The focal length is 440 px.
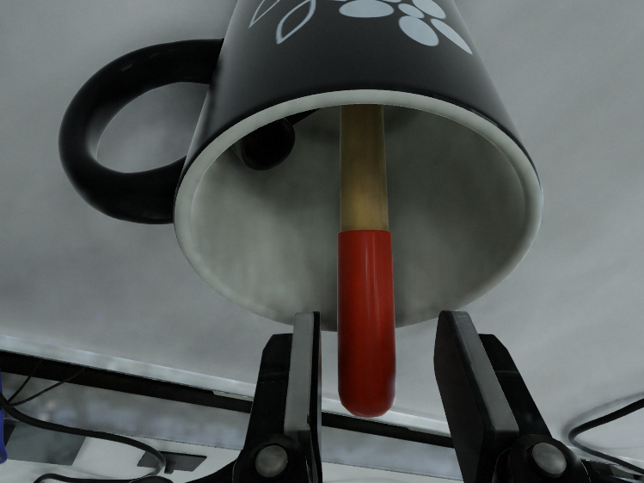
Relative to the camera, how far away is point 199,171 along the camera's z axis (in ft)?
0.272

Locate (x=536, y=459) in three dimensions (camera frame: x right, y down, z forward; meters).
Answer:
(0.035, 0.035, 0.073)

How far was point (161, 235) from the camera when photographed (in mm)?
251

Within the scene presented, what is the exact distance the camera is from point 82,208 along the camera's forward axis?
234mm

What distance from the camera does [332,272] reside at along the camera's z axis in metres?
0.142

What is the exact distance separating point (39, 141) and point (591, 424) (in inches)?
22.17

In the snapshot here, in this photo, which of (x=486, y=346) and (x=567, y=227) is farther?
(x=567, y=227)

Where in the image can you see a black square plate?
(190,461)

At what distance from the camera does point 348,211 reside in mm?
120

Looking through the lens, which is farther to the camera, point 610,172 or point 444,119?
point 610,172

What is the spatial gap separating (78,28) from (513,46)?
0.543ft

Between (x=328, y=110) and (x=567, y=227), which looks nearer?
(x=328, y=110)

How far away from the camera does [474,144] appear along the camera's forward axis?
0.129 metres

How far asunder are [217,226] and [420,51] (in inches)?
2.67

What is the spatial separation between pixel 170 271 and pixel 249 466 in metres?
0.221

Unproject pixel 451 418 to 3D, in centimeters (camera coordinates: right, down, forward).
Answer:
(3.0, 4.0, 10.3)

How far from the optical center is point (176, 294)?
0.300m

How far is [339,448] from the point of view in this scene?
603 mm
